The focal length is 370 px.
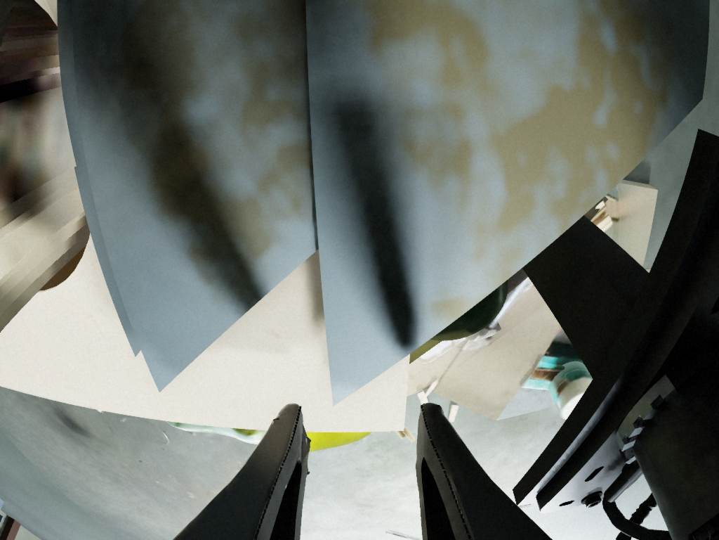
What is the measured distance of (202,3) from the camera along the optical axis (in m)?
0.055

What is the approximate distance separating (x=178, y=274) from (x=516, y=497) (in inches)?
8.44

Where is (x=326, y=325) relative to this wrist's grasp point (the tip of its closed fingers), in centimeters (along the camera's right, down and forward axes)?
(-0.9, -2.7, -0.3)

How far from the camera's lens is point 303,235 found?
3.26 inches

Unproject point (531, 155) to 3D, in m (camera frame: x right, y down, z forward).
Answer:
(0.036, -0.024, 0.071)

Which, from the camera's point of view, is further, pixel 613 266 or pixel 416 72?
pixel 613 266

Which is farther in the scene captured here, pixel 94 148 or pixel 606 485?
pixel 606 485

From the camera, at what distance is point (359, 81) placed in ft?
0.208

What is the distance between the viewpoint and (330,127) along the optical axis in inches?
2.67

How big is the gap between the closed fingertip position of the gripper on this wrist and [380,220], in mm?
54

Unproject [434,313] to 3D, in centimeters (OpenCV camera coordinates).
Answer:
(1.9, 1.1, 9.2)

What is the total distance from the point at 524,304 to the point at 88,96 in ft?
2.422

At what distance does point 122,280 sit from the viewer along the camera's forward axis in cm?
8.8

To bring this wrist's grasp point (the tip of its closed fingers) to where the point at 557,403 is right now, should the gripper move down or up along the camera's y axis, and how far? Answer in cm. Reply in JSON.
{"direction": "down", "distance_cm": 26.7}

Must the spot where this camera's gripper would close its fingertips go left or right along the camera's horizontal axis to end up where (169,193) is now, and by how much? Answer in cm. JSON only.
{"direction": "left", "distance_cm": 4.4}

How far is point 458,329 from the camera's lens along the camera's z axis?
0.558 m

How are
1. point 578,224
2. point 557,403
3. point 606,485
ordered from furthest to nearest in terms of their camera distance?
1. point 557,403
2. point 578,224
3. point 606,485

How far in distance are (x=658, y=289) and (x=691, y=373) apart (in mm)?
36

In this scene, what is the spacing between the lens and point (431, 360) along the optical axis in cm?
70.2

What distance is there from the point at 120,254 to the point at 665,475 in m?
0.193

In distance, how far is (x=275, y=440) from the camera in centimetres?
7.6

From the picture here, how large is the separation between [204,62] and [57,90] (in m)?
0.041

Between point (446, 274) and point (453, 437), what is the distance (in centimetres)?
3.8

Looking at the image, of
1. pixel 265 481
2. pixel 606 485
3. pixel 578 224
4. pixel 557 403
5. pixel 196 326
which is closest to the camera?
pixel 265 481

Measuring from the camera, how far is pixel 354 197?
0.075 m

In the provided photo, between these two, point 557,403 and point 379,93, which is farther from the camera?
point 557,403

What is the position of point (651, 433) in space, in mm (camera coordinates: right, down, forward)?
(113, 63, 103)
